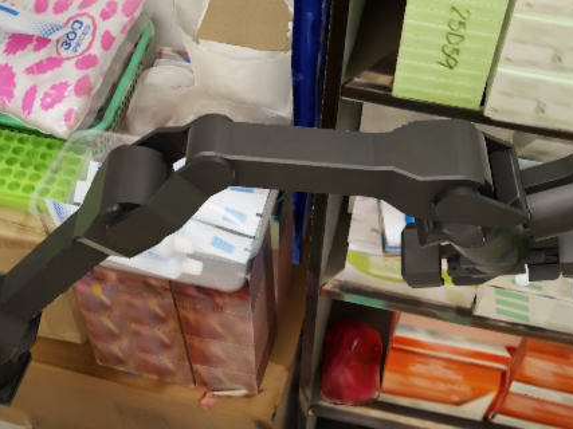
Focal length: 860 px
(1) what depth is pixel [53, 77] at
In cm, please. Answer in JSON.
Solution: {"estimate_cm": 101.7}
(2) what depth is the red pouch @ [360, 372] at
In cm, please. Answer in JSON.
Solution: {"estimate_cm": 130.5}
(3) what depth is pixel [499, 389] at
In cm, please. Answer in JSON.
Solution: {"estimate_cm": 126.1}
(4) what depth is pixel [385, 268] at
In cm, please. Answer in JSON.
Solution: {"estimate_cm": 104.6}
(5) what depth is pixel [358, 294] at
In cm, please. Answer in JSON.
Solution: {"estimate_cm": 107.6}
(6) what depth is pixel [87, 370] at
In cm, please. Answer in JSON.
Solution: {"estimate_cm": 125.3}
